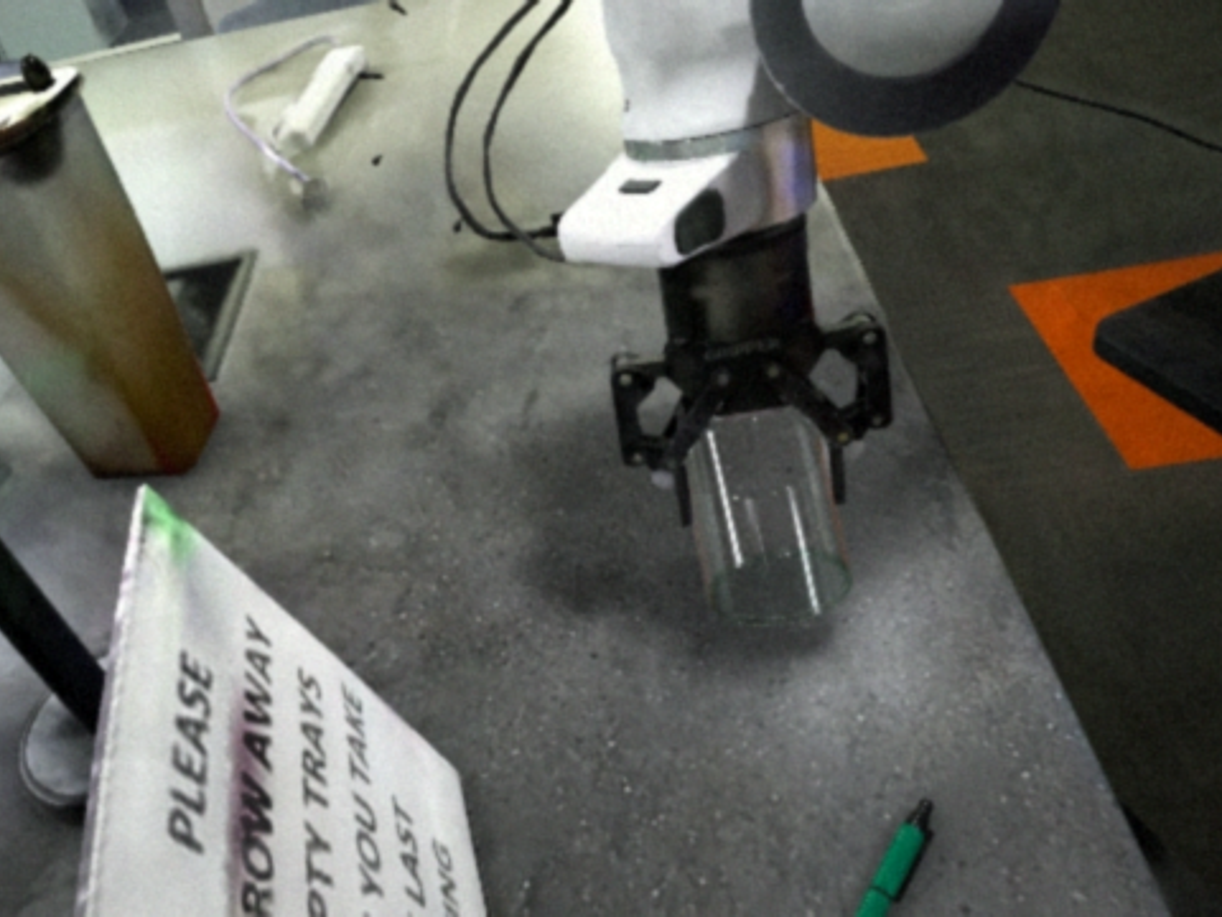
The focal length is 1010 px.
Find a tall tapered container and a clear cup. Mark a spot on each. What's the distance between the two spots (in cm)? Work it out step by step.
Tall tapered container: pixel (42, 90), depth ≈ 67.6 cm
Clear cup: pixel (775, 551), depth ≈ 51.0 cm
Offset across the image ≈ 53.4 cm
Depth offset = 67.6 − 51.0 = 16.6 cm
Total distance = √(offset across the image² + depth offset²) = √(53.4² + 16.6²) = 55.9 cm
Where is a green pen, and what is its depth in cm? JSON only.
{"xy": [912, 844], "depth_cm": 46.7}
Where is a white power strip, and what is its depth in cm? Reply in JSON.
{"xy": [322, 108], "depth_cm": 126.3}
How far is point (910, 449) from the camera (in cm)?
66.4
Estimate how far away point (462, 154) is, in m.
1.14
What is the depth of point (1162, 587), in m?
1.66
